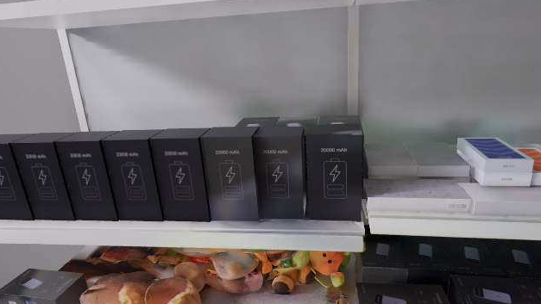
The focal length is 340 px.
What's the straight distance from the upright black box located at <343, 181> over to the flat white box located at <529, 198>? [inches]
12 inches
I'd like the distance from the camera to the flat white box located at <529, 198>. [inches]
23 inches
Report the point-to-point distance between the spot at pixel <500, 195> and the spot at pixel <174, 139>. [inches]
23 inches
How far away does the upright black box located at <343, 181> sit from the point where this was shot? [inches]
25 inches
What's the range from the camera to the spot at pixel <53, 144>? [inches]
27 inches
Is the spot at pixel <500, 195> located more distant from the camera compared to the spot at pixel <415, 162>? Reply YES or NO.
NO
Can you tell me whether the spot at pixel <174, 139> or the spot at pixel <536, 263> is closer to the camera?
the spot at pixel <174, 139>
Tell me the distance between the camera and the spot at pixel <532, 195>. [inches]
24 inches
